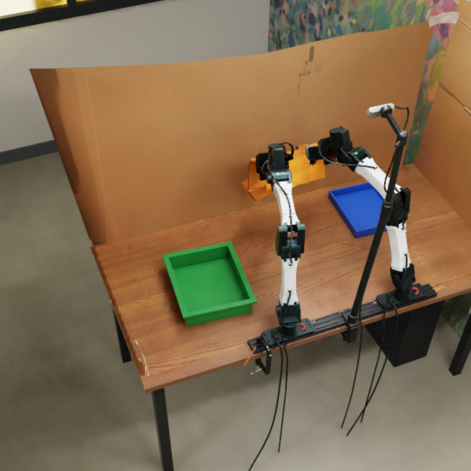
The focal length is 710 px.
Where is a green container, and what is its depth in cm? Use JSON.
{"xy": [199, 278], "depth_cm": 292.4}
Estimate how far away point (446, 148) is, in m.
3.154
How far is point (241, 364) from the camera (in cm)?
356.2
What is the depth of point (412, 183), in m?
3.330
